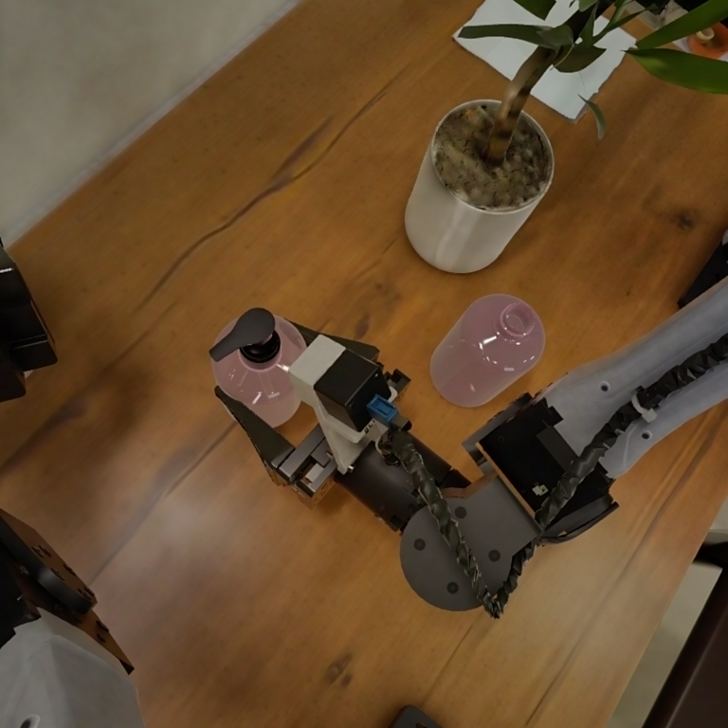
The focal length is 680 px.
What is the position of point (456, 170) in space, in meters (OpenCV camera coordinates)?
(0.072, -0.152, 0.530)

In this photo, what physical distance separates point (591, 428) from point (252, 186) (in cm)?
38.0

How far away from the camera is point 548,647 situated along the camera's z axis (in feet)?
1.729

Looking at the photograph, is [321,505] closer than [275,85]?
Yes

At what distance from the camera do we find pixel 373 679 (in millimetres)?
499

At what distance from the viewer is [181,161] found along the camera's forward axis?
0.607m

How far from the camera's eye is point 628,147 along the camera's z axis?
69.7 cm

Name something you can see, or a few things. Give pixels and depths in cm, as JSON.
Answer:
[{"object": "pink bottle", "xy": [493, 354], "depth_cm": 48.0}, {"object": "potted plant", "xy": [471, 164], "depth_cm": 53.2}, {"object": "pump", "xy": [260, 345], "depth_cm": 41.2}]

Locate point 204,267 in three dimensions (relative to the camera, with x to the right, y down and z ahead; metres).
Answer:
(-0.137, -0.082, 0.579)

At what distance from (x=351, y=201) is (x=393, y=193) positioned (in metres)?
0.042

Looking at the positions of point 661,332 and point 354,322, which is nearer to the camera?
point 661,332

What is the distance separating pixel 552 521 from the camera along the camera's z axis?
41.9 centimetres

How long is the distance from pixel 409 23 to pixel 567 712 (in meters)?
0.654

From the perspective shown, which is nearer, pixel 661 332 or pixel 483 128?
pixel 661 332

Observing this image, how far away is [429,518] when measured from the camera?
1.141 ft

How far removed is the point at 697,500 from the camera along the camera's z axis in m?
0.586

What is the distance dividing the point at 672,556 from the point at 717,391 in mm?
289

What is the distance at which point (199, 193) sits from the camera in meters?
0.600
